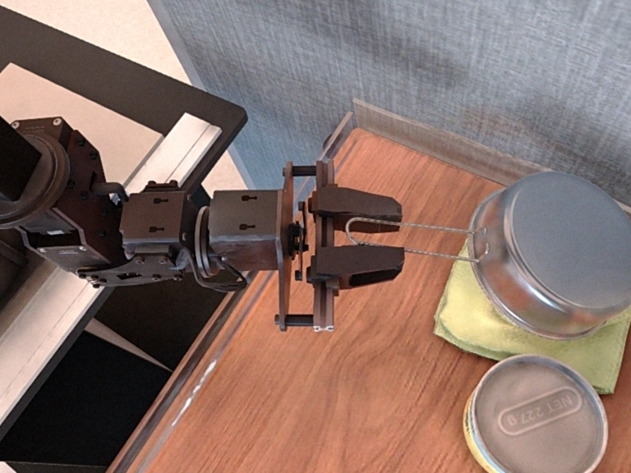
The surface at (x=158, y=340) and the saucepan at pixel (x=596, y=262) sit about 78.3 cm from each other.
Looking through the camera, the saucepan at pixel (x=596, y=262) is about 28.2 cm away.
The surface at (x=158, y=340) has a depth from the camera of 92.0 cm.
Between the surface at (x=307, y=33) and the surface at (x=123, y=310), the object deeper in the scene is the surface at (x=123, y=310).
From the viewpoint of this photo, the surface at (x=408, y=107) is 39.8 cm away.
